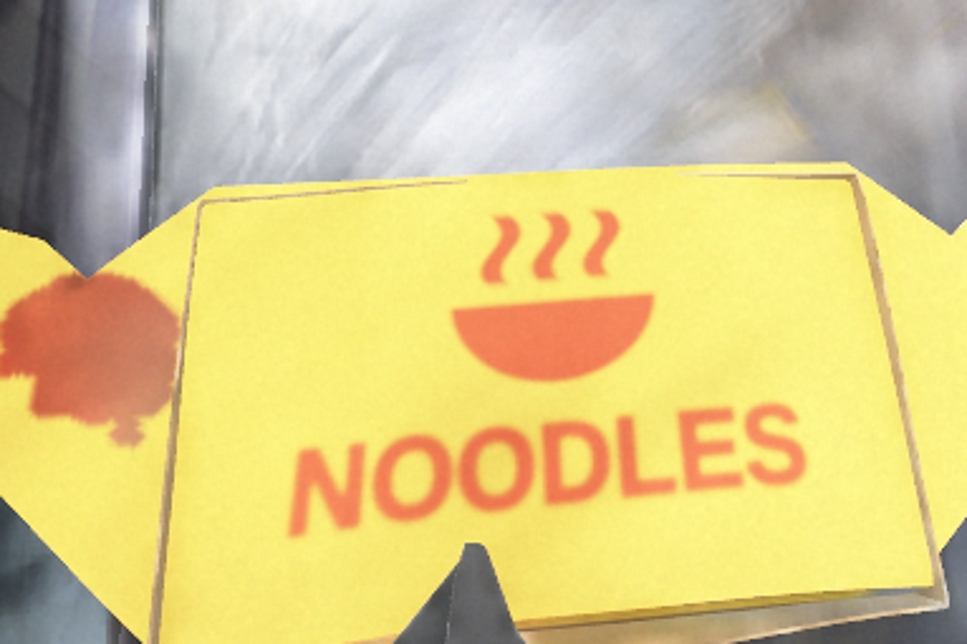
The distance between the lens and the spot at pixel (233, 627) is 14.9 cm.
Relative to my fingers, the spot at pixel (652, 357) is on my right.
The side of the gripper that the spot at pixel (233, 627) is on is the left.
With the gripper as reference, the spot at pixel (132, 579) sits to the left.
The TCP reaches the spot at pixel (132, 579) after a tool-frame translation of 7.6 cm left, 2.5 cm down and 3.0 cm forward.
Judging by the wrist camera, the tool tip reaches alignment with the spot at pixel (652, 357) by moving up.
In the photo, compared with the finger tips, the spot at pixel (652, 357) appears higher.
